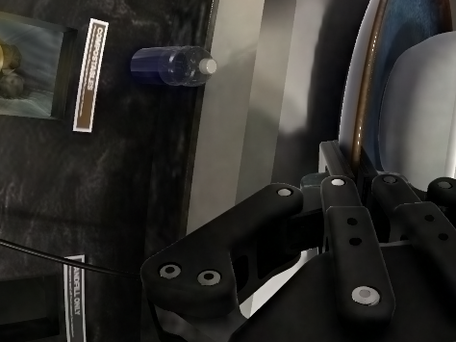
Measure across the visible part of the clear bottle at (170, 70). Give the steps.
Actual span: about 5.9 cm
Edges: (169, 84), (172, 46)
Span in the image = sqrt((172 - 169)^2 + (84 - 46)^2) = 38 px
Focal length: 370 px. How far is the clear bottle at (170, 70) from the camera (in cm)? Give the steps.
Depth = focal length * actual span / span in the image = 370 * 5.9 / 38 = 57.4 cm
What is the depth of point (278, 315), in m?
0.072
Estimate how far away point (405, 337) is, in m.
0.063
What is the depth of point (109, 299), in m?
0.621
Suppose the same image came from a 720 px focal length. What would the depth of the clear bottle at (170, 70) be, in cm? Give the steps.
Depth = focal length * actual span / span in the image = 720 * 5.9 / 38 = 111.8 cm
